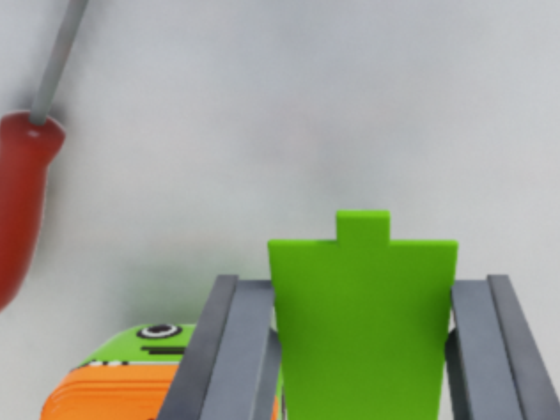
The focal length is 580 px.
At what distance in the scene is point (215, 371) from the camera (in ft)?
0.333

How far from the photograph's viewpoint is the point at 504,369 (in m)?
0.094

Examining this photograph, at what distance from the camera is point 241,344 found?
10.6 cm

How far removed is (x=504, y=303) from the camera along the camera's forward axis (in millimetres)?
105

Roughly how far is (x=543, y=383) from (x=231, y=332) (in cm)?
5.4

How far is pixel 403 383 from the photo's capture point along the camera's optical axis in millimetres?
130

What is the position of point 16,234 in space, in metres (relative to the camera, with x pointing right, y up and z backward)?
(-0.073, -0.006, -0.181)

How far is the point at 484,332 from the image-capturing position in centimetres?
10.1

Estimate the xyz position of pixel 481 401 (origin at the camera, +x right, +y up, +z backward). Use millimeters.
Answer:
(33, -30, -90)

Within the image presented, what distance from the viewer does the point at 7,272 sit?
0.188m

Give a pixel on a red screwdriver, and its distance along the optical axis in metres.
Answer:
(15,206), 0.176 metres

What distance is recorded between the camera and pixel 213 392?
0.322ft

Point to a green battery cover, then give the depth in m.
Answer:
(362,357), 0.126 m

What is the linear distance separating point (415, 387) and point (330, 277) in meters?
0.038
